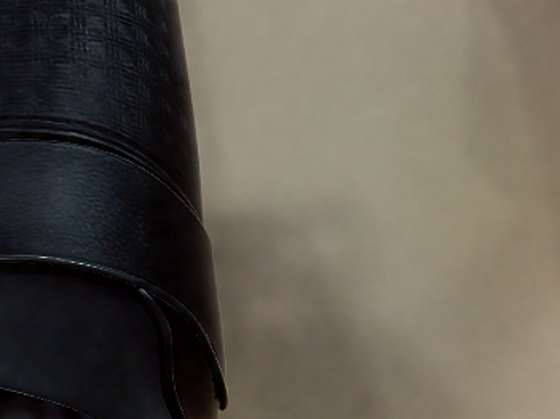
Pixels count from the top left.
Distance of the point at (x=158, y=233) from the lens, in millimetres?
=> Approximately 121 millimetres.
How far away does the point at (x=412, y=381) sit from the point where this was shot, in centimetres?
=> It's about 34.3 centimetres away.
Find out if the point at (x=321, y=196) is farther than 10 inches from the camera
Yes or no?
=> yes
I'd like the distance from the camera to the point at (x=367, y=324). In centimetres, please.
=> Somewhere near 34.5 centimetres.
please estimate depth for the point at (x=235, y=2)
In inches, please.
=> Close to 14.1 inches.
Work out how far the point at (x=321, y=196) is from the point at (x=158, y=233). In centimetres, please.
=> Just about 23.3 centimetres.
